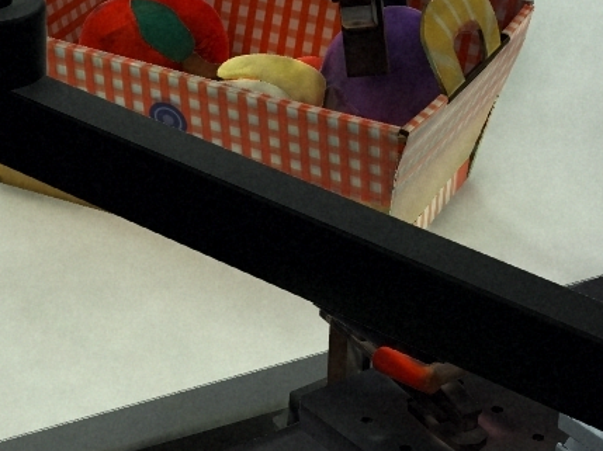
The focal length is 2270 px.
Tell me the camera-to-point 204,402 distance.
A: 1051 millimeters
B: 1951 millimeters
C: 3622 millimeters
A: 1051 millimeters
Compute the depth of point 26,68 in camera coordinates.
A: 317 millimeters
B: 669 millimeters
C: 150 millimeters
B: 669 millimeters
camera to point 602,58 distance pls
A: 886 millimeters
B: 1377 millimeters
B: 1377 millimeters
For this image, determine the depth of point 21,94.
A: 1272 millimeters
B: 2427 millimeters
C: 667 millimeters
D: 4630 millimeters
C: 667 millimeters
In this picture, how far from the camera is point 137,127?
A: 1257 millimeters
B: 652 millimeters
B: 652 millimeters
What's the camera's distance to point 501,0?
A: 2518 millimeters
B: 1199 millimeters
B: 1199 millimeters
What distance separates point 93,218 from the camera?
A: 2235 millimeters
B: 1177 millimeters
B: 1177 millimeters
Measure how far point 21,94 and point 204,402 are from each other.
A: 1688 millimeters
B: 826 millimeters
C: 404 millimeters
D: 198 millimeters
C: 404 millimeters
